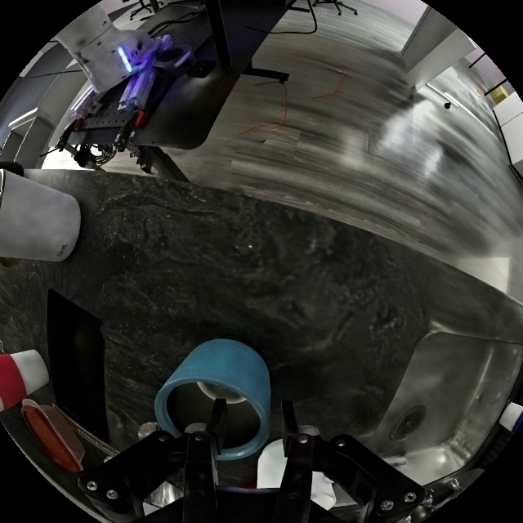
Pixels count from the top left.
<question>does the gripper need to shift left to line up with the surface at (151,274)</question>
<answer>Yes</answer>
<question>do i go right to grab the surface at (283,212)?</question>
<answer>Yes</answer>
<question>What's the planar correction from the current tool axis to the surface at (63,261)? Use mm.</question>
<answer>Move 272 mm left and 106 mm up.</answer>
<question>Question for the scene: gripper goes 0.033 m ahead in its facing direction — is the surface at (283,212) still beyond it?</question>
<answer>Yes</answer>
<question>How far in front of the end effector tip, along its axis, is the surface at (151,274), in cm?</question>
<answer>7.5 cm or so.</answer>
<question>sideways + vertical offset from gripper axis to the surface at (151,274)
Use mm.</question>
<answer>Move the gripper 110 mm left and 91 mm up.</answer>
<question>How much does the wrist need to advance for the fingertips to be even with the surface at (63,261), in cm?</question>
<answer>7.7 cm ahead.</answer>
